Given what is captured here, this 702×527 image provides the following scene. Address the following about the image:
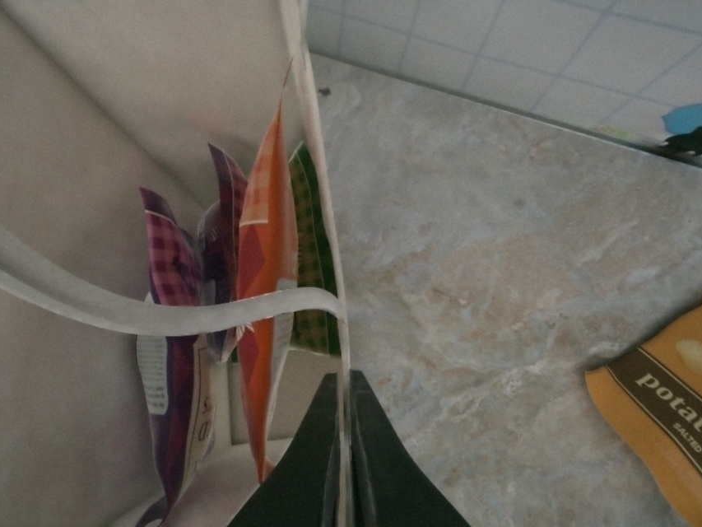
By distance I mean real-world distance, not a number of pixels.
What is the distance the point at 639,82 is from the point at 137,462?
19.29 inches

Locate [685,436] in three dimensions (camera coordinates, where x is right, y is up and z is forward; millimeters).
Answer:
(260, -136, 308)

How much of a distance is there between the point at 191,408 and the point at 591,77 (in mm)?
434

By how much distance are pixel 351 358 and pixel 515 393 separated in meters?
0.151

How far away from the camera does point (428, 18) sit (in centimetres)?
35.8

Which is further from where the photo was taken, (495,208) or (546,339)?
(495,208)

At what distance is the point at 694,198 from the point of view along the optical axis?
38.7 centimetres

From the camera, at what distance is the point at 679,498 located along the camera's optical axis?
304mm

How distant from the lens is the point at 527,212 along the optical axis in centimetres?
38.1

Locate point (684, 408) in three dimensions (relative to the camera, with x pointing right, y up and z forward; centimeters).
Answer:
(26.8, -11.8, 31.9)

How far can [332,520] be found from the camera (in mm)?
72

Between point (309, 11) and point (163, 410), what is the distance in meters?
0.409

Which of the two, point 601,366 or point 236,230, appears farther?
point 601,366

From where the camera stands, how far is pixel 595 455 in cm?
33.8

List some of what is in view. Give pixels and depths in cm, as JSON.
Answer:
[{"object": "orange candy bag", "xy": [261, 236], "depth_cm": 13.0}, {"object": "purple candy bag", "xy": [190, 397], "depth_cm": 16.4}]

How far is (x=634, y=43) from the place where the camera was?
0.322 m

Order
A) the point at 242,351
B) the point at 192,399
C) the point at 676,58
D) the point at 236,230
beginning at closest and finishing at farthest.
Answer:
the point at 242,351
the point at 192,399
the point at 236,230
the point at 676,58

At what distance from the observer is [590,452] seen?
0.338 m
